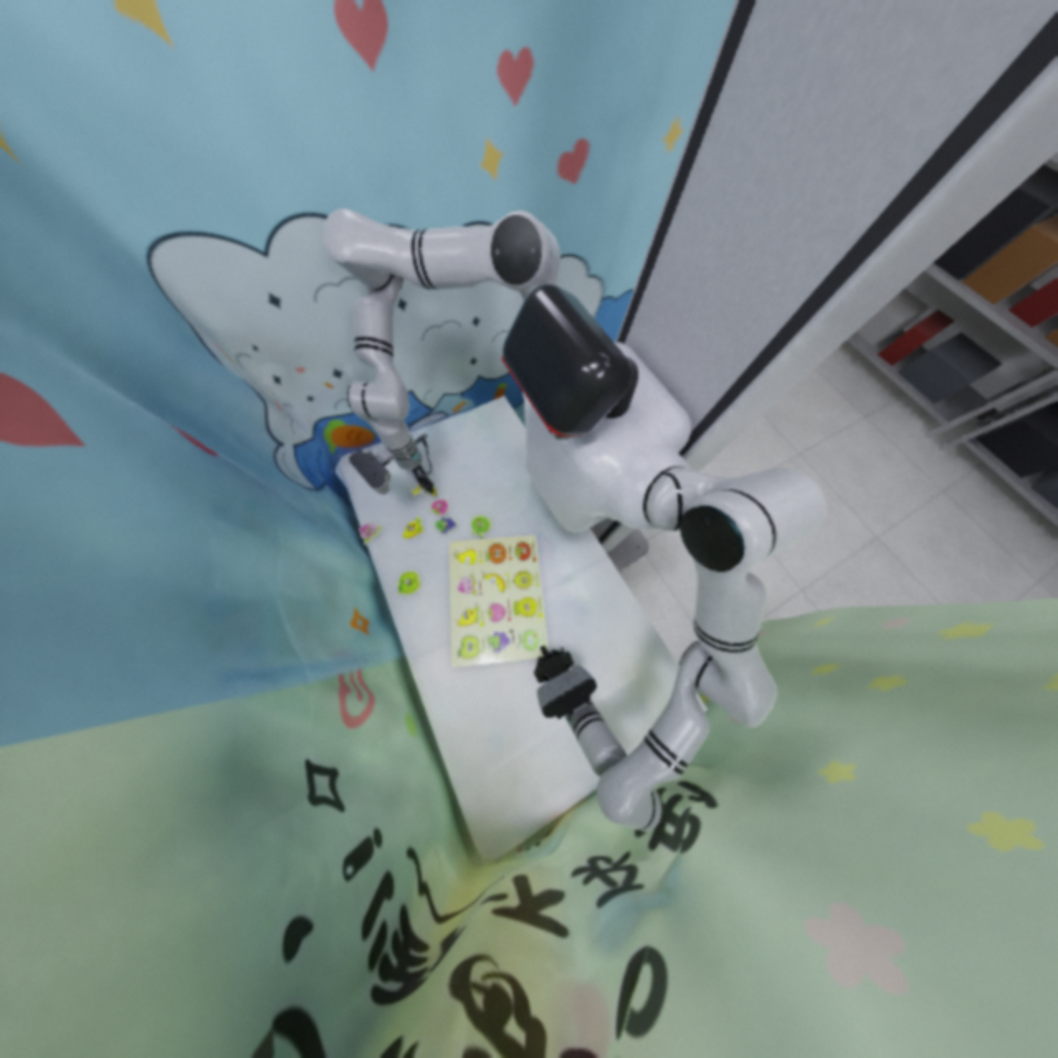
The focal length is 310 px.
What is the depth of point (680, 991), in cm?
26.7
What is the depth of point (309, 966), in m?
0.261
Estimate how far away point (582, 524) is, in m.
0.579
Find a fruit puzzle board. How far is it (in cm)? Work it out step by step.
Location: (478, 586)
Edge pixels: (491, 539), (500, 662)
Size in pixels = √((500 - 491)² + (662 - 539)²) = 123 px
True size ≈ 29.7 cm
Distance from the camera = focal length × true size / size in pixels = 310 × 29.7 / 123 = 74.9 cm
